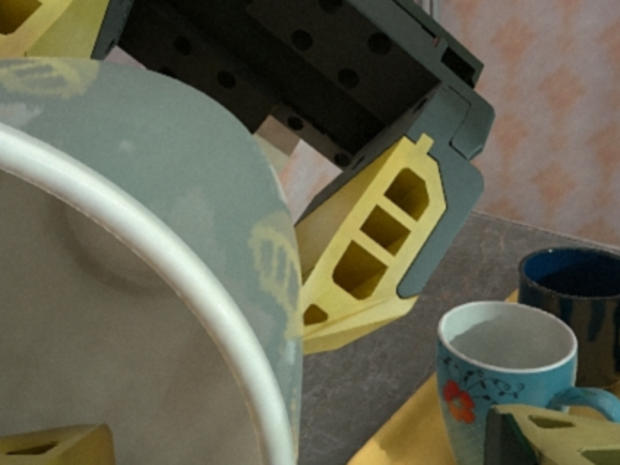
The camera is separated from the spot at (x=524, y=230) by 76.4 cm.
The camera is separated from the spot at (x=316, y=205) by 18.3 cm.
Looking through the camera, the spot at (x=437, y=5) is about 87.5 cm away.
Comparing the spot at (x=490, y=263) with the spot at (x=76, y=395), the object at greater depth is the spot at (x=490, y=263).
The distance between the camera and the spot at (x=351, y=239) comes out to 14.0 cm.
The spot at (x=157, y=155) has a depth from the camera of 6.6 cm.
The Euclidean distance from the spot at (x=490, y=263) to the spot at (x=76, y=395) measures 60.9 cm.
